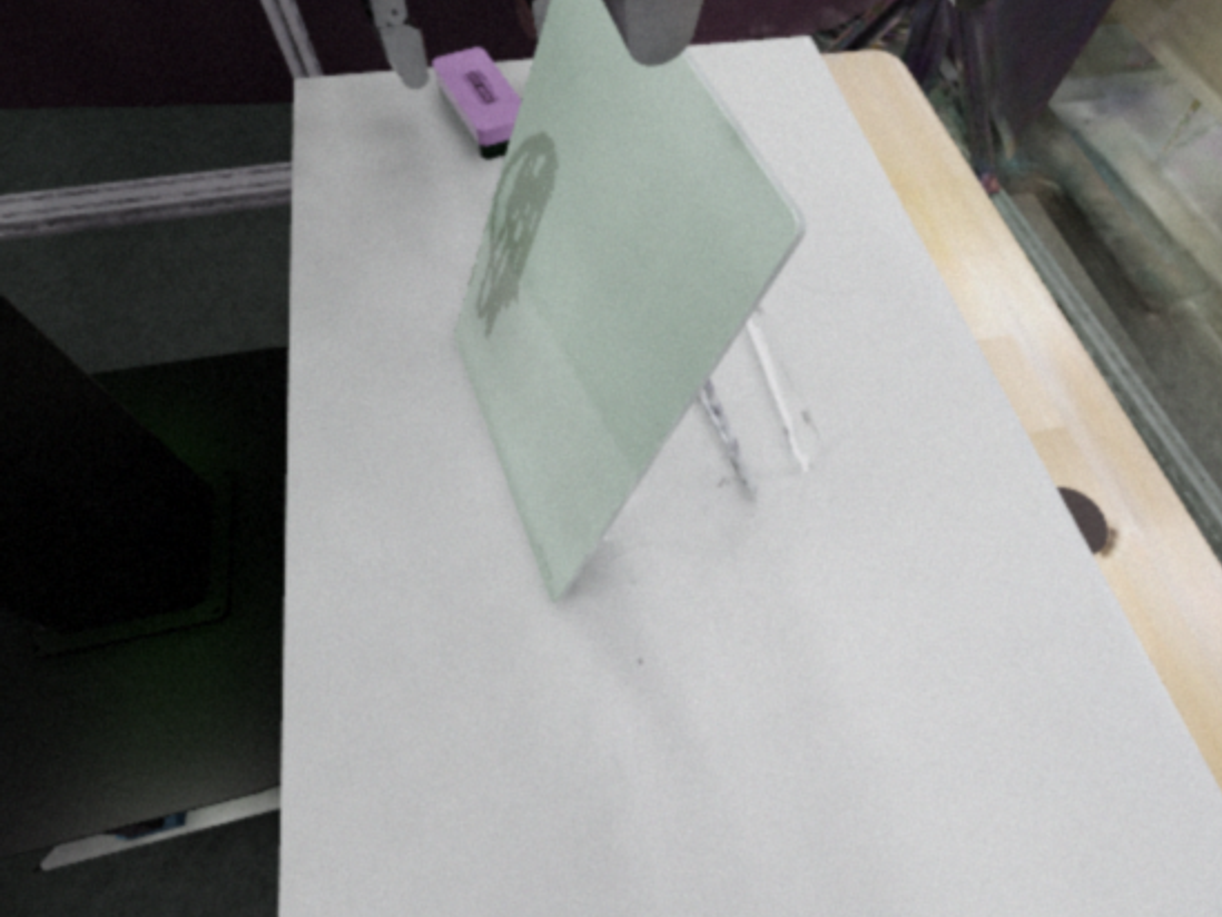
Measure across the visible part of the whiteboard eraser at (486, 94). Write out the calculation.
True size ≈ 5.5 cm
Edges: (454, 116), (507, 81)
Apparent size = √((507 - 454)² + (116 - 81)²) = 64 px
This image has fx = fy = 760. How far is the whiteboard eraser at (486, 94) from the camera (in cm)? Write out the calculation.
Distance from the camera = focal length × true size / apparent size = 760 × 5.5 / 64 = 65.3 cm
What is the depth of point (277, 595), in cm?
80.5
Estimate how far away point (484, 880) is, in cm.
38.3
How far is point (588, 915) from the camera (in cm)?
37.9
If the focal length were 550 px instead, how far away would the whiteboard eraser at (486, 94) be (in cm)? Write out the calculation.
Distance from the camera = focal length × true size / apparent size = 550 × 5.5 / 64 = 47.3 cm
